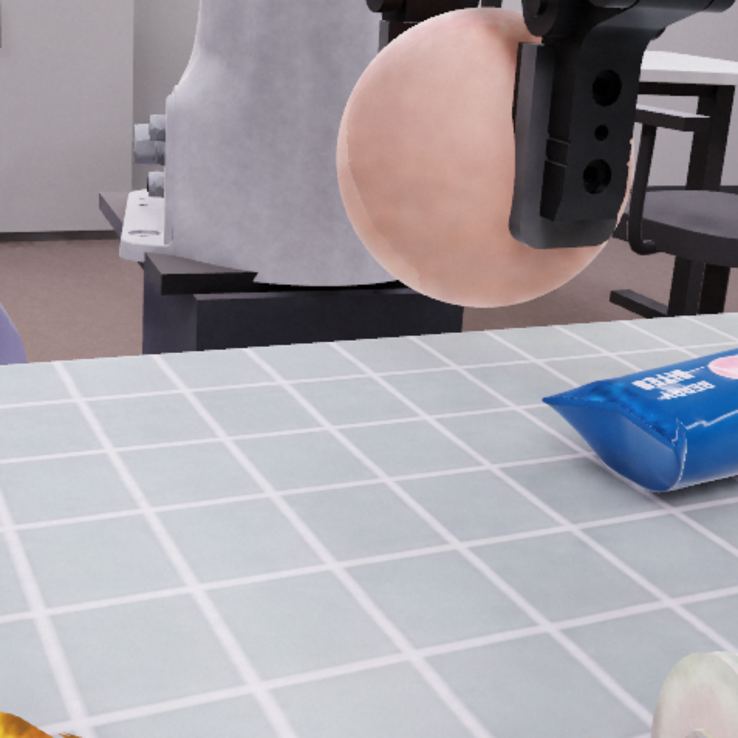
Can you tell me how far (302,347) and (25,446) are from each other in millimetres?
146

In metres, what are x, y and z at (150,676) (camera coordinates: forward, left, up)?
(0.267, 0.048, -0.068)

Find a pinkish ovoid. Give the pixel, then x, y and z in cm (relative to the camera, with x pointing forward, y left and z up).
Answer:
(447, 130), at (22.1, -1.5, 4.4)

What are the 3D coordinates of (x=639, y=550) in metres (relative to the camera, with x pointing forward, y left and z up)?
(0.342, -0.078, -0.052)

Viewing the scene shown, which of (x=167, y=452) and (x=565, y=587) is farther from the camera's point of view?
(x=167, y=452)

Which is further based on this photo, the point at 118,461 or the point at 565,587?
the point at 118,461

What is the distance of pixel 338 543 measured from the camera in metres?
0.334

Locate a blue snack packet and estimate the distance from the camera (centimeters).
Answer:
(672,447), 35.2 centimeters

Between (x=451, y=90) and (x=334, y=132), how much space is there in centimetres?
36.0

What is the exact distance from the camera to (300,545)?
0.332m

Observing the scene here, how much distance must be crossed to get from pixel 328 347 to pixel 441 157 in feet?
0.935

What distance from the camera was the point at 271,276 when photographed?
22.89 inches

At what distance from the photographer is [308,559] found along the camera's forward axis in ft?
1.063

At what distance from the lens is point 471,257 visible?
0.229 metres

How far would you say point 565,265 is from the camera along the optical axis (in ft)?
0.775

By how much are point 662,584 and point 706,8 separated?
0.578ft

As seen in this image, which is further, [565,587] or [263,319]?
[263,319]

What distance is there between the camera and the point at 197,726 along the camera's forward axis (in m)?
0.251

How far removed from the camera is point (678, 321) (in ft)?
1.909
